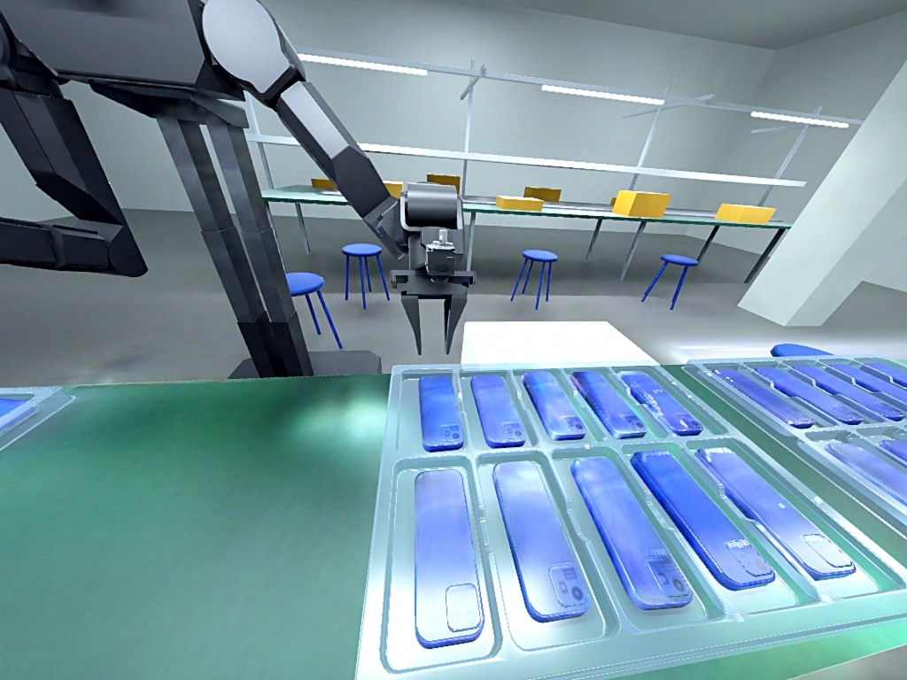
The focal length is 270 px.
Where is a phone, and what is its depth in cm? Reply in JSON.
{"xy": [445, 421], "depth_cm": 35.2}
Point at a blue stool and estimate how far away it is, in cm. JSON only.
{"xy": [295, 279], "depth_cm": 150.9}
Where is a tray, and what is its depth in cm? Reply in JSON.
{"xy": [817, 456], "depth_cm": 34.4}
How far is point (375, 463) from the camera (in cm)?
31.4
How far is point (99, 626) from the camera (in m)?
0.195
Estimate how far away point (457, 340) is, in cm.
192.8
